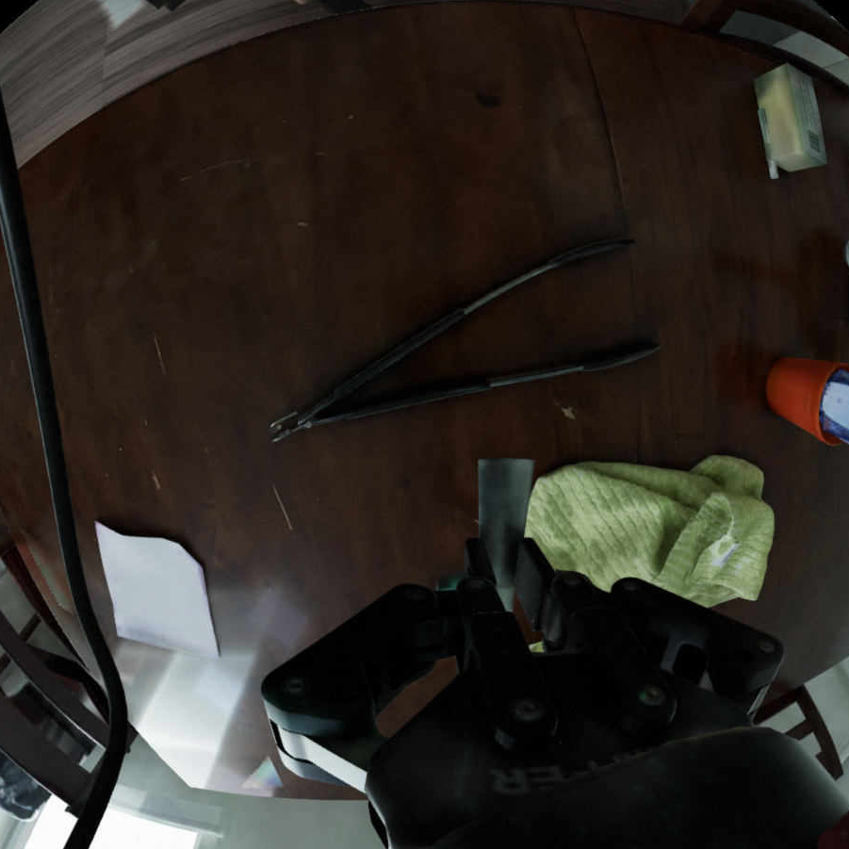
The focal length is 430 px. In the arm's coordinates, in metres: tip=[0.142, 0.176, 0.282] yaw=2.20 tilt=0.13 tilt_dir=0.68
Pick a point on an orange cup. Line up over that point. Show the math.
Orange cup: pixel (799, 397)
Spot straight below the gripper: (457, 432)
Offset right in the picture ≈ 0.306 m
Offset up in the picture ≈ 0.064 m
Picture right, in the arm's axes = (cos(yaw), sin(yaw)) = (cos(2.20), sin(2.20)) = (-0.589, 0.808)
Picture up, in the arm's axes = (-sin(yaw), cos(yaw)) = (-0.808, -0.589)
Move = offset right × picture right + offset up × picture up = 0.306 × (-0.589, 0.808) + 0.064 × (-0.808, -0.589) = (-0.232, 0.210) m
Goal = tip + move = (0.142, 0.176) + (-0.232, 0.210) = (-0.090, 0.386) m
Distance to move = √((-0.232)² + 0.210²) = 0.313 m
Lined up before moving (within 0.02 m)? 0.313 ≥ 0.02, so no
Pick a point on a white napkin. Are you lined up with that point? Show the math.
White napkin: pixel (151, 591)
Spot straight below the gripper: (457, 432)
Offset right in the picture ≈ -0.331 m
Offset up in the picture ≈ -0.177 m
Picture right, in the arm's axes = (cos(yaw), sin(yaw)) = (cos(2.20), sin(2.20)) = (-0.589, 0.808)
Picture up, in the arm's axes = (-sin(yaw), cos(yaw)) = (-0.808, -0.589)
Move = offset right × picture right + offset up × picture up = -0.331 × (-0.589, 0.808) + (-0.177) × (-0.808, -0.589) = (0.338, -0.163) m
Goal = tip + move = (0.142, 0.176) + (0.338, -0.163) = (0.480, 0.013) m
Distance to move = √(0.338² + (-0.163)²) = 0.375 m
Lined up (within 0.02 m)? 0.375 ≥ 0.02, so no
